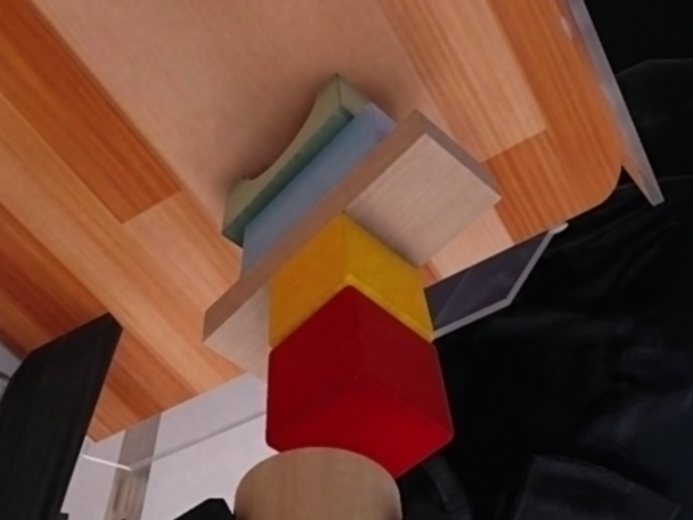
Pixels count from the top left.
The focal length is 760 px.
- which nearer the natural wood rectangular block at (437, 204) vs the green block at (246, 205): the natural wood rectangular block
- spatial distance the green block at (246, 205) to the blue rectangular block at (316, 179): 3 cm
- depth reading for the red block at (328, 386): 15 cm
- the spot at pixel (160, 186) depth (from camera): 27 cm
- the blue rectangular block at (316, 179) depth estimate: 22 cm
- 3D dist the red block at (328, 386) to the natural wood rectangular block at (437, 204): 6 cm
